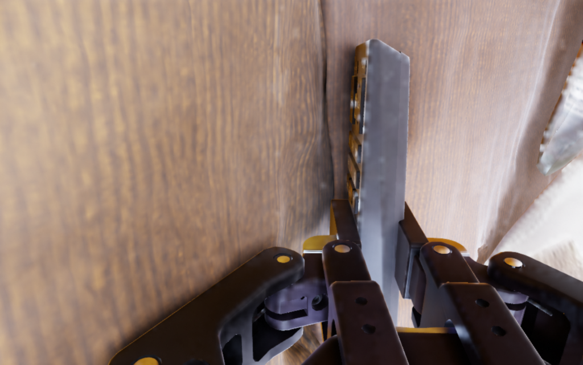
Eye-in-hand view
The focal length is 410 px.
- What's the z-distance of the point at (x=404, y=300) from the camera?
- Around 22.3 cm
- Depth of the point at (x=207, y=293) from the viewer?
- Around 10.1 cm
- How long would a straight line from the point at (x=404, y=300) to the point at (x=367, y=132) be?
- Around 12.6 cm
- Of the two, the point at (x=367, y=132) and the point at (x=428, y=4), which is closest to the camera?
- The point at (x=367, y=132)
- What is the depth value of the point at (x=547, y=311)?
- Around 11.3 cm
